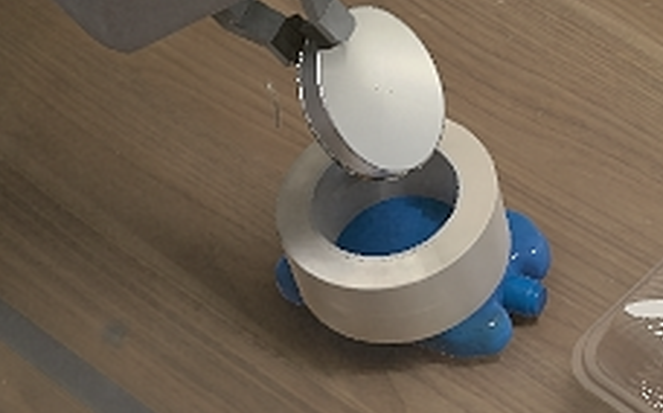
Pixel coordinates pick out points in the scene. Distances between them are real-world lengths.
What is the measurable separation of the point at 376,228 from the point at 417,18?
0.178m

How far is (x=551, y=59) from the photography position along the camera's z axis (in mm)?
1194

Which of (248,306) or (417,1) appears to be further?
(417,1)

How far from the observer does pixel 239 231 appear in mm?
1164

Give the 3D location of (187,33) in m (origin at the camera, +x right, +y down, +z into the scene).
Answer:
(-0.088, -0.106, 1.268)

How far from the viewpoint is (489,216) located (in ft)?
3.403

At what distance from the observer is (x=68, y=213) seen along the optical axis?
1198 mm

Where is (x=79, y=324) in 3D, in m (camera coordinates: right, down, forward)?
(-0.138, 0.065, 1.147)

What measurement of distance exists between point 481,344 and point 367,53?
171 millimetres

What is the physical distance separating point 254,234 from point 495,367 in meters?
0.171

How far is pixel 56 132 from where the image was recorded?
1.240 m

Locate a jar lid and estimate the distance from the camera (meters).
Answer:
(364, 82), 0.989 meters

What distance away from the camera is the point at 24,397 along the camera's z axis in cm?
112.4

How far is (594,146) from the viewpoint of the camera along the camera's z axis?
1.147 meters

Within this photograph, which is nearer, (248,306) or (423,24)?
(248,306)

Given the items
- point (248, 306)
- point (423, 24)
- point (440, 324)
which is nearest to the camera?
point (440, 324)

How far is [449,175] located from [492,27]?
167 millimetres

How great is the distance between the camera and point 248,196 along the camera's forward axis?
1.178 meters
